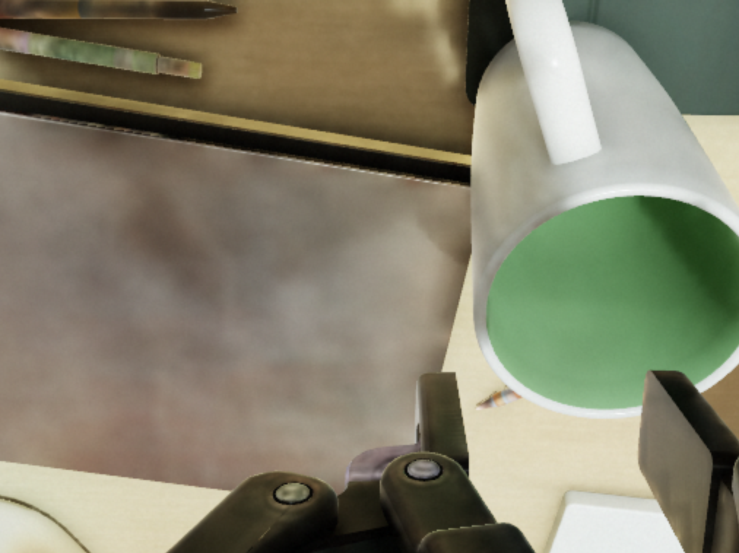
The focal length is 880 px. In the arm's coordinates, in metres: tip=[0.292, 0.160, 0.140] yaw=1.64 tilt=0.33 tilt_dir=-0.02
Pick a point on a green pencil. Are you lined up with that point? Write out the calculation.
Green pencil: at (47, 41)
Where the gripper would land: (489, 20)
Offset right in the image ≈ -0.186 m
Offset up in the image ≈ -0.014 m
Image right, in the arm's axes = (cos(yaw), sin(yaw)) = (cos(1.64), sin(1.64)) = (-0.069, 0.998)
Image up, in the arm's axes = (-sin(yaw), cos(yaw)) = (-0.998, -0.069)
Move = offset right × image right + offset up × image up = -0.186 × (-0.069, 0.998) + (-0.014) × (-0.998, -0.069) = (0.027, -0.185) m
Goal = tip + move = (0.292, 0.160) + (0.027, -0.185) = (0.319, -0.025) m
Length of the move = √(0.027² + (-0.185)²) = 0.187 m
Lined up (within 0.02 m)? 0.187 ≥ 0.02, so no
